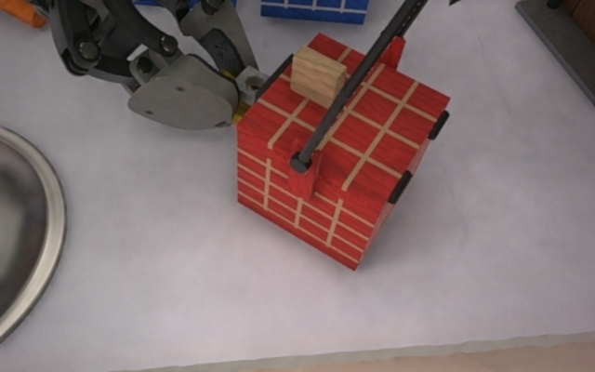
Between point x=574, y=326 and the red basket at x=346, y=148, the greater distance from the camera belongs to point x=574, y=326.
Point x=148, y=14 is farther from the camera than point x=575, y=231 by 2.3 in.
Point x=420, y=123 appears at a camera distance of 9.7 in.
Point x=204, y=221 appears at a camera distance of 11.1 in.
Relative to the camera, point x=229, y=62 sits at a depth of 11.4 in.
